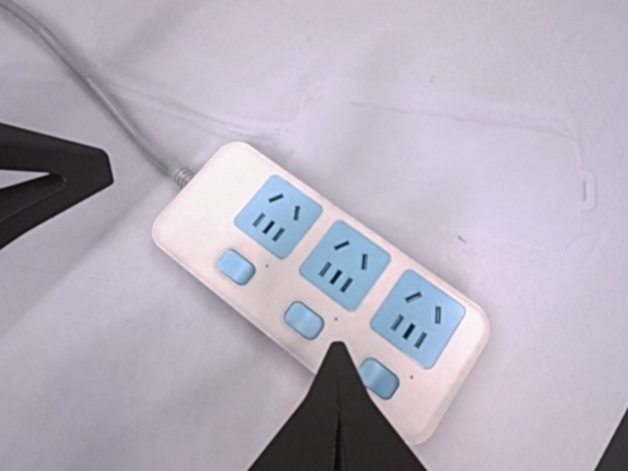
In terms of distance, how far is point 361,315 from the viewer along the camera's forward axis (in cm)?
13.3

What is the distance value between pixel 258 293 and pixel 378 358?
6.3 centimetres

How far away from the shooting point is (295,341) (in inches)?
5.26

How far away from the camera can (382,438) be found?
2.11 inches

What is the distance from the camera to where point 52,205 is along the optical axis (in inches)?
4.54

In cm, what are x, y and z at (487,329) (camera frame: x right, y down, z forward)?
(8.1, 4.3, 12.7)

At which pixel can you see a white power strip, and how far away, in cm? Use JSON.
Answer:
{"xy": [407, 362], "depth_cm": 12.6}

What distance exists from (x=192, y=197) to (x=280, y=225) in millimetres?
49

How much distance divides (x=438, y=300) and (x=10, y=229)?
0.166 metres

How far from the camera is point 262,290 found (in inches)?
5.54

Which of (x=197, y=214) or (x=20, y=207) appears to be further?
(x=197, y=214)

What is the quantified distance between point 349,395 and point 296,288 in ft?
0.245

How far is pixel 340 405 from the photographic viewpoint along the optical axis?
6.4cm

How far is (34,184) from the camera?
11.5 centimetres

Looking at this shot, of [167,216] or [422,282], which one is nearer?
[422,282]

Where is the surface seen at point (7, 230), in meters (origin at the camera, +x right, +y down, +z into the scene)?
(-0.103, -0.002, 0.109)

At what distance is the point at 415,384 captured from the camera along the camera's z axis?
0.124 metres
